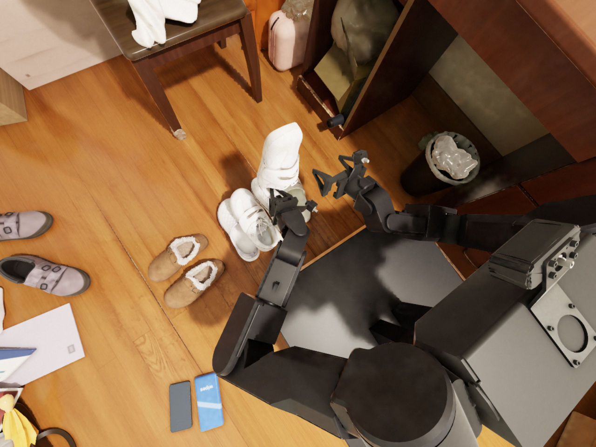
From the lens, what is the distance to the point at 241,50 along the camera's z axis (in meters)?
1.19

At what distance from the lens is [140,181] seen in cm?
97.1

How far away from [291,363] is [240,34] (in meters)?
1.00

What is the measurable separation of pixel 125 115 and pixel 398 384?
1.33 m

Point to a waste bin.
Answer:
[448,164]

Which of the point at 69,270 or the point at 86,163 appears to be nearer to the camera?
the point at 69,270

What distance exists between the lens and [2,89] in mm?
888

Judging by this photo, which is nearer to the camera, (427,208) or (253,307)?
(253,307)

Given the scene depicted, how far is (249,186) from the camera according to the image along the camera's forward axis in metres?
1.03

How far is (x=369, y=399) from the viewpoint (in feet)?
0.86

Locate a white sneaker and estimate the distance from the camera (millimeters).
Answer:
(271, 173), 577 millimeters

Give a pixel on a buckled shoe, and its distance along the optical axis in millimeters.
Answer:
[30,274], 766 millimeters

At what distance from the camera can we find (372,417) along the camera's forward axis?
0.24 metres

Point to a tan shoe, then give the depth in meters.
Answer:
[196,244], 0.855 meters

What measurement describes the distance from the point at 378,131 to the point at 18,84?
1594 mm

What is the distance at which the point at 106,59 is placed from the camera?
107.0 centimetres

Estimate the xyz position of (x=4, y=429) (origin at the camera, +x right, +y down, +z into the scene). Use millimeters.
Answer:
(-852, 598, 678)

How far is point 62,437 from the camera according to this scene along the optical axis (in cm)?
75.5

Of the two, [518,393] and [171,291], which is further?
[171,291]

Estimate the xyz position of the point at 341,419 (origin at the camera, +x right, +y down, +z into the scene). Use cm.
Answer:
(5.5, 24.9, 29.6)

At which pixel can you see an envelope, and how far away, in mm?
(59, 328), 816 mm

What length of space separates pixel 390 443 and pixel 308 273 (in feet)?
1.72
